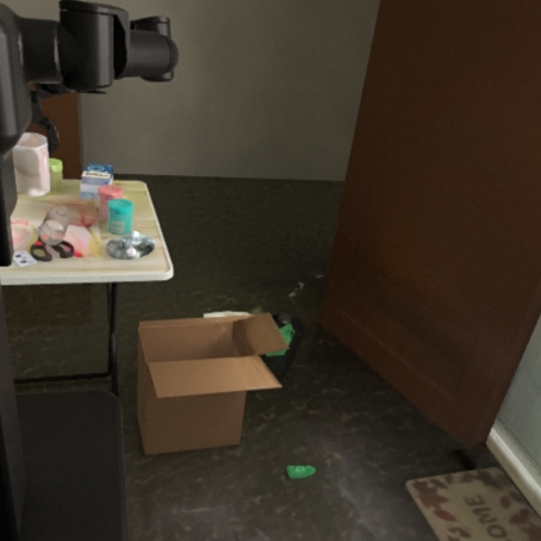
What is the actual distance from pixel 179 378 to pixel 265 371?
25.1cm

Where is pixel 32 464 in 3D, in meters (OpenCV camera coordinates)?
(-0.549, 0.445, 1.356)

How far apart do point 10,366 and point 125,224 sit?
21.19 inches

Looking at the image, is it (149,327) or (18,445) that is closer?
(18,445)

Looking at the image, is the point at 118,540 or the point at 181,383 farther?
the point at 181,383

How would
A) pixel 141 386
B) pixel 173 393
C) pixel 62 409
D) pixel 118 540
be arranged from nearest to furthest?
pixel 118 540, pixel 62 409, pixel 173 393, pixel 141 386

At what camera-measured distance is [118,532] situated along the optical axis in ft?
4.025

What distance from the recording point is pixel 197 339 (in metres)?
1.919

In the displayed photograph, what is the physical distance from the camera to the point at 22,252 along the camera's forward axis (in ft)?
4.716

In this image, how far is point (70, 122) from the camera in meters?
3.358

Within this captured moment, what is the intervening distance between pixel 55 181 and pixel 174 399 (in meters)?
0.720

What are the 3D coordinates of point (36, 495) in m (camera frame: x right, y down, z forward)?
(-0.514, 0.490, 1.282)

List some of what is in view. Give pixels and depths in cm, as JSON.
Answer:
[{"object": "clear bottle", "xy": [50, 229], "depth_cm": 143.9}, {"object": "open brown cardboard box", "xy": [192, 364], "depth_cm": 171.2}]

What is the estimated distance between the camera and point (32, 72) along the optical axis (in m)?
1.036

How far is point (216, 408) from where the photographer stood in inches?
72.14

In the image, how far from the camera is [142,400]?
183.2 cm

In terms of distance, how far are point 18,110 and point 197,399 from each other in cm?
104.7

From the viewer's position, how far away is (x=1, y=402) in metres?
1.042
